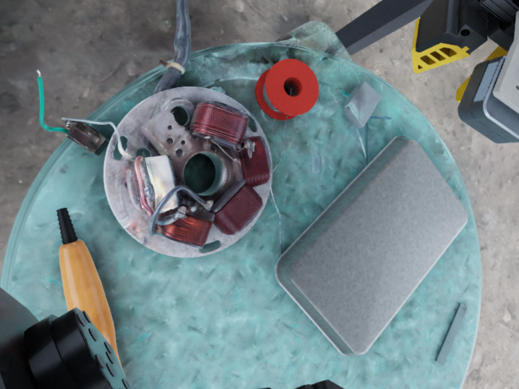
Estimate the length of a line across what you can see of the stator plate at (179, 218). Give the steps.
True size ≈ 12.7 cm
Opposite edges: (187, 86), (187, 257)
Size in pixels = 257 - 86 = 171 px
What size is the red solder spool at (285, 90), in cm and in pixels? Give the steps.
True size ≈ 5.2 cm
Opposite edges: (258, 104), (315, 75)
Size in pixels = √((315 - 258)² + (104 - 75)²) = 64 px
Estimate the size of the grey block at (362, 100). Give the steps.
True size ≈ 3.7 cm
Opposite edges: (350, 121), (371, 86)
Size in pixels = √((371 - 350)² + (121 - 86)²) = 41 px
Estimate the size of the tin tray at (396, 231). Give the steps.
True size ≈ 17.7 cm
Opposite edges: (309, 318), (443, 178)
Size in pixels = √((443 - 309)² + (318 - 178)²) = 194 px
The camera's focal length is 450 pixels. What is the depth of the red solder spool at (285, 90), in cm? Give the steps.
Distance = focal length × true size / size in pixels = 450 × 5.2 / 64 = 36.6 cm
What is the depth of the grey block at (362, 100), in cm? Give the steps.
Distance = focal length × true size / size in pixels = 450 × 3.7 / 41 = 40.6 cm
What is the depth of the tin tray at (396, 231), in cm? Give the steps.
Distance = focal length × true size / size in pixels = 450 × 17.7 / 194 = 41.1 cm
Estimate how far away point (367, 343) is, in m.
0.380
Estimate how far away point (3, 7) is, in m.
0.713
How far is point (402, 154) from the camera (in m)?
0.411
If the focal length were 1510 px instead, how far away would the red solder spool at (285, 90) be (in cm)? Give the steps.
Distance = focal length × true size / size in pixels = 1510 × 5.2 / 64 = 122.7 cm
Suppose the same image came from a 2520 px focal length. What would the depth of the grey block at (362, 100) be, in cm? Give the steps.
Distance = focal length × true size / size in pixels = 2520 × 3.7 / 41 = 227.4 cm
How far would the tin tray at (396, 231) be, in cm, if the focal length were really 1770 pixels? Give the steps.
Distance = focal length × true size / size in pixels = 1770 × 17.7 / 194 = 161.5 cm
